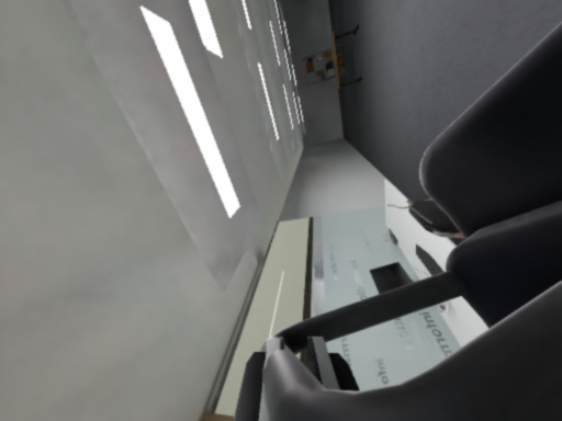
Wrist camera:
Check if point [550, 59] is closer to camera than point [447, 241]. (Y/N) Y.
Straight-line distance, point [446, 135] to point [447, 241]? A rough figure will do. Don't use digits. One hundred seventy-nine centimetres.
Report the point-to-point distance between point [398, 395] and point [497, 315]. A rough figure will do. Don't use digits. Twelve centimetres.
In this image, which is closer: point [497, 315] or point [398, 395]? Point [398, 395].
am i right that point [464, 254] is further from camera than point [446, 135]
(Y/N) N.
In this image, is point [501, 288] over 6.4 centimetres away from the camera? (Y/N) Y.
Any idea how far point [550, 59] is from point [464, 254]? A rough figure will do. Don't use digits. Ten centimetres.
